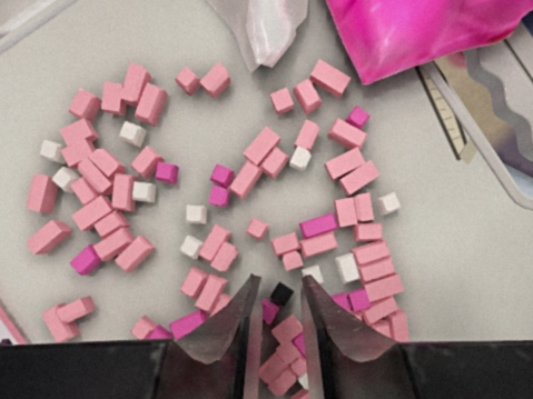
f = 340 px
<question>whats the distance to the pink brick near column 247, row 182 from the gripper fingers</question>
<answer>Approx. 44 millimeters.</answer>
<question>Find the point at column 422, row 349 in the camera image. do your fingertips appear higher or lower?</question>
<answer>Higher.</answer>
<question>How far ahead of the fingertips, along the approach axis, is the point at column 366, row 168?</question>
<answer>Approx. 42 millimeters.</answer>
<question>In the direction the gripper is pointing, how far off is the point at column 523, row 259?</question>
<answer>Approx. 14 millimeters.</answer>
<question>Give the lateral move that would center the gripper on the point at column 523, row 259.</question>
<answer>Right by 118 millimeters.</answer>
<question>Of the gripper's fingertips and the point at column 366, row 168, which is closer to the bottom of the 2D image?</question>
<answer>The gripper's fingertips.</answer>
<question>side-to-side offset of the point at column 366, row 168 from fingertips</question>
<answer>Right by 40 millimeters.</answer>
